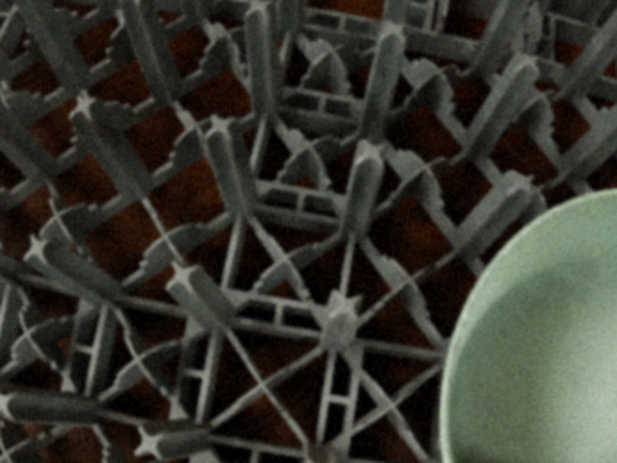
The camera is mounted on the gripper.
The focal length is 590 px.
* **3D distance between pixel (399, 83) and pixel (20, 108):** 20.2 cm
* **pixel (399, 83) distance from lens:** 31.0 cm
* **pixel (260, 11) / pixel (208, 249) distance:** 11.9 cm
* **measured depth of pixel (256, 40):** 22.7 cm
